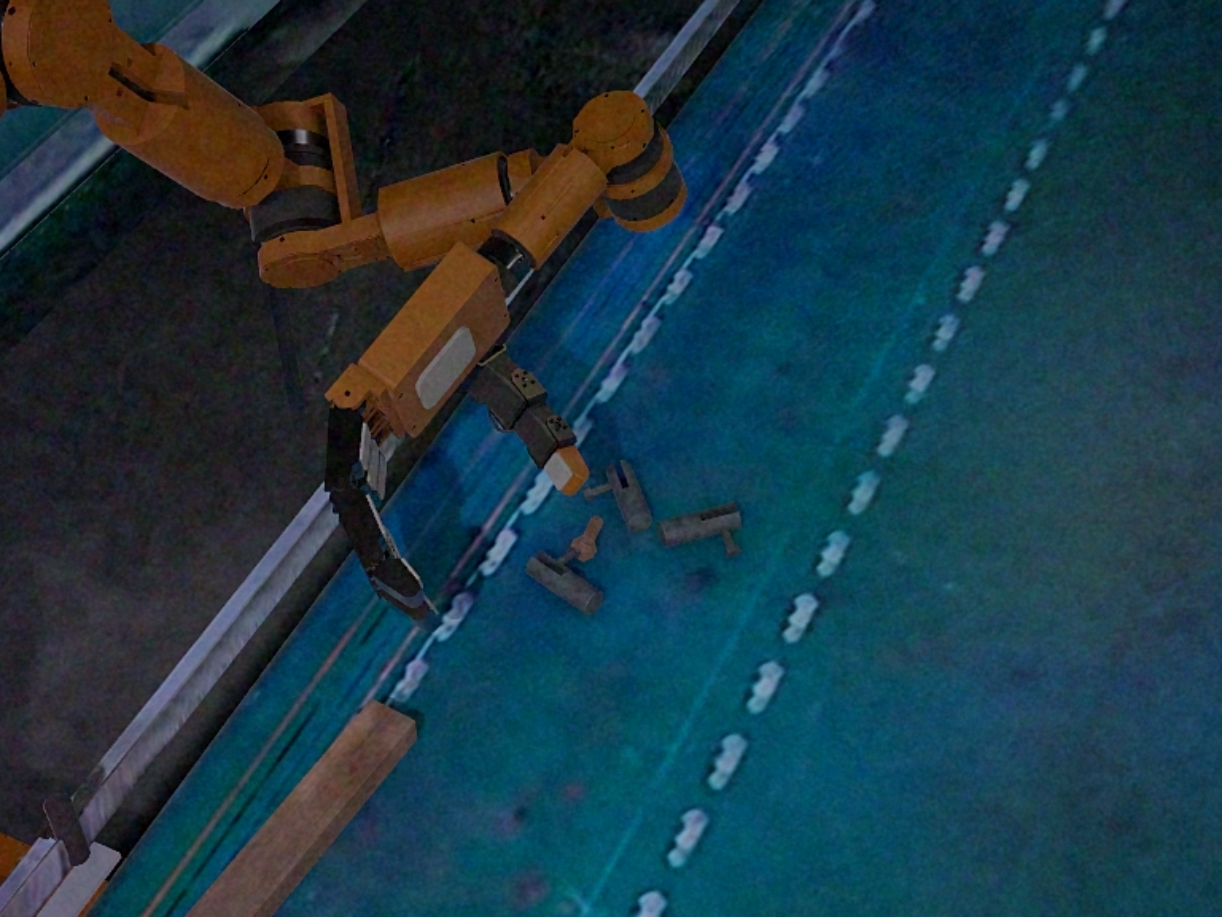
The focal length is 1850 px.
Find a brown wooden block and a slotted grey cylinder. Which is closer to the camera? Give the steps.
Brown wooden block: pixel (295, 820), depth ≈ 133.1 cm
Slotted grey cylinder: pixel (681, 530), depth ≈ 152.0 cm
Compare the depths: 133.1 < 152.0
Answer: brown wooden block
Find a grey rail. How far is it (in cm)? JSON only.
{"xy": [167, 712], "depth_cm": 143.4}
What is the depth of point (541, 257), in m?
1.425
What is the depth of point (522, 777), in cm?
137.6
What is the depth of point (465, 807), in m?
1.360
